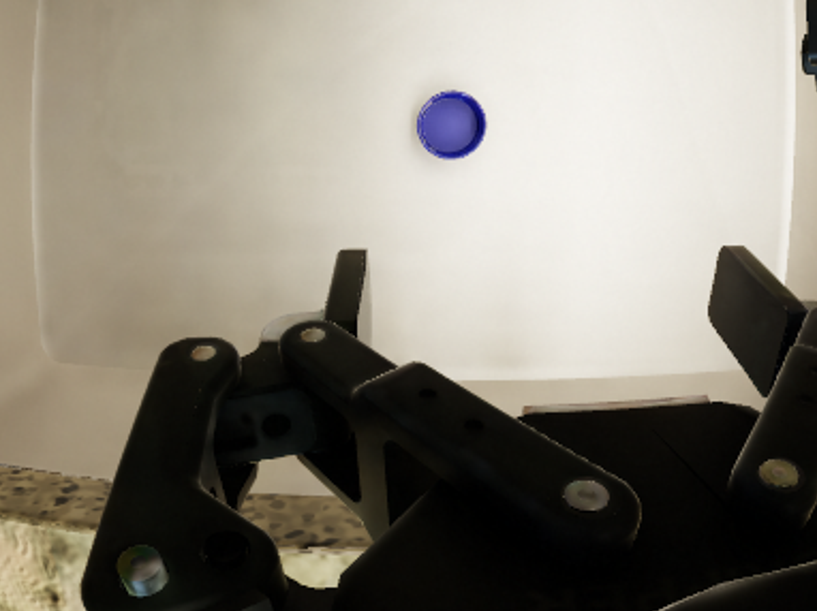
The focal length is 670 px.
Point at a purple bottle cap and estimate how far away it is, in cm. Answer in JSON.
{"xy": [445, 124], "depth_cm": 29.5}
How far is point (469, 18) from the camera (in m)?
0.293
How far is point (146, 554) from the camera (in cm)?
6.1
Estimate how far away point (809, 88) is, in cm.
29.6
